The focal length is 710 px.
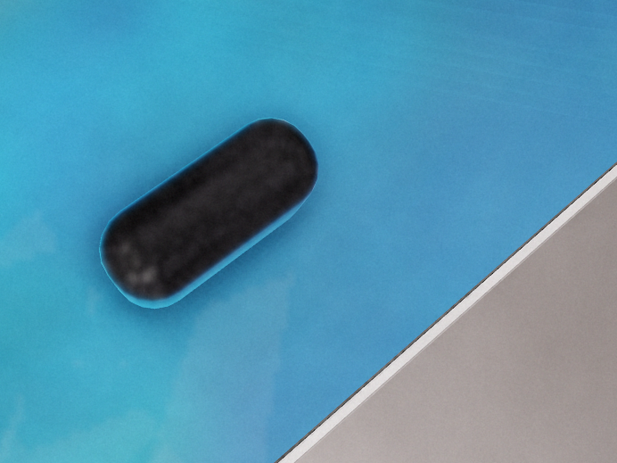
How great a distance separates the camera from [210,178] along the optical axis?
15.1cm

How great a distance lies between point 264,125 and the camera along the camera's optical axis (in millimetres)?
157

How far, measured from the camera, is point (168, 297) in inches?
6.03

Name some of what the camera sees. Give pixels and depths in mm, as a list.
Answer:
- small black case (206, 201): 149 mm

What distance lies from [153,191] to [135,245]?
0.01 meters

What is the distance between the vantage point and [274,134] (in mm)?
155

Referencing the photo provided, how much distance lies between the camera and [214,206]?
5.88 inches

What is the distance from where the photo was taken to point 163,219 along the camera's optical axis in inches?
5.79

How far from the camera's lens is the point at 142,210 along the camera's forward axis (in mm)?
148

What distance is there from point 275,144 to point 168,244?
1.24 inches

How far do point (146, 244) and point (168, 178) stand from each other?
0.056 feet

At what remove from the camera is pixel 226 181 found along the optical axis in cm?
15.1

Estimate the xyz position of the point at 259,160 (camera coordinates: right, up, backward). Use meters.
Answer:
(-0.011, 0.015, -0.153)

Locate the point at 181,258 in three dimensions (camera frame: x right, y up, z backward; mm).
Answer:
(-26, -6, -148)
